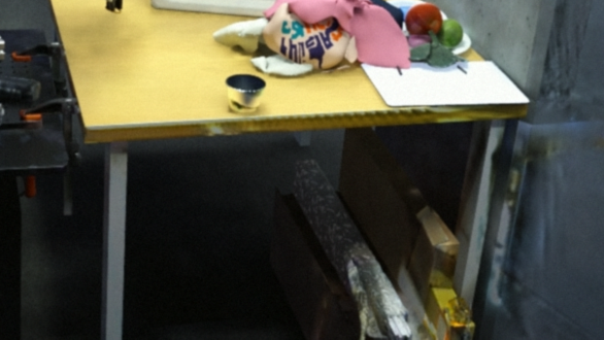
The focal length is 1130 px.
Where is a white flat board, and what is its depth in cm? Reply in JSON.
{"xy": [415, 93], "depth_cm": 231.0}
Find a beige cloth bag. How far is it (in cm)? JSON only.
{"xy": [333, 41], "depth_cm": 236.5}
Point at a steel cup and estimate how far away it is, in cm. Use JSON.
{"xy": [240, 86], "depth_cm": 223.4}
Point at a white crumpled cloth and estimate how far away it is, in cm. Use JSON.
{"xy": [246, 39], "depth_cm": 243.4}
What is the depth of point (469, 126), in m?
2.594
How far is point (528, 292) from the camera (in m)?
2.541
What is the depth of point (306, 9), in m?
2.344
